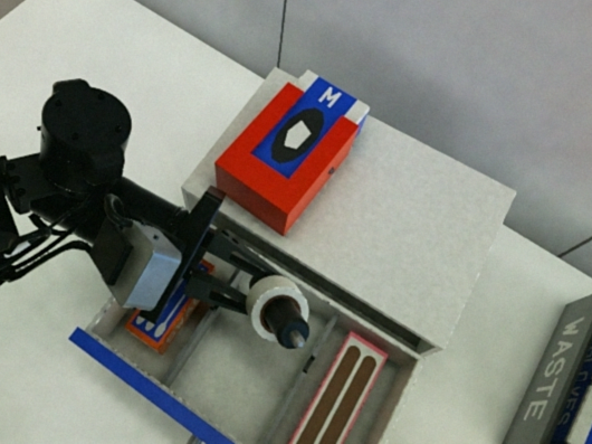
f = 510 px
> Which has the larger depth value, the holder or the black cylinder?
the holder
> How far should the jaws open to grab the black cylinder, in metres?
approx. 0.024 meters
> Which one's nearer, the tape roll or the box seen at (294, 142)?
the tape roll
